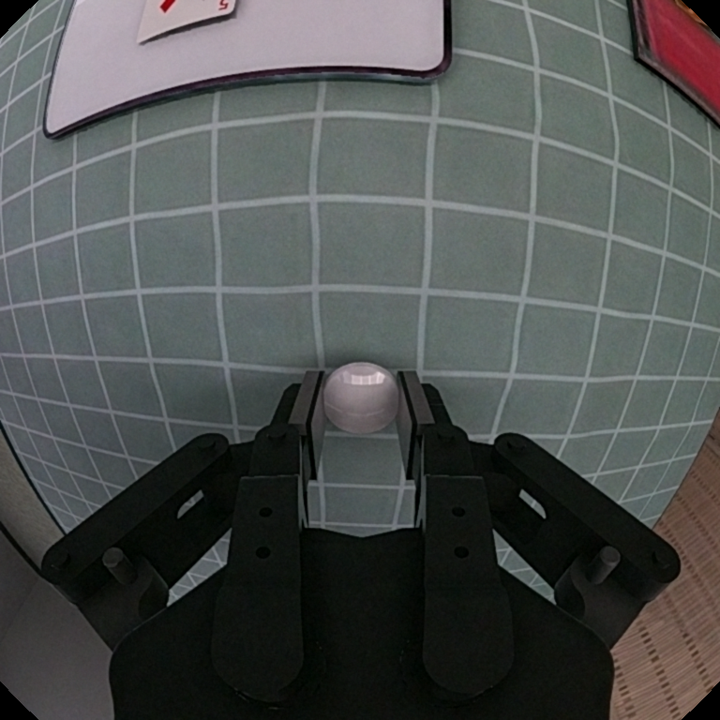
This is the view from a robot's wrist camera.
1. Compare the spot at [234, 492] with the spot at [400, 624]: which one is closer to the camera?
spot at [400, 624]
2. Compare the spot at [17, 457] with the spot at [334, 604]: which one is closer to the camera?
spot at [334, 604]
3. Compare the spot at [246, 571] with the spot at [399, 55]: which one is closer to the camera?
spot at [246, 571]
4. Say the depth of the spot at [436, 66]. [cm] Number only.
9.6
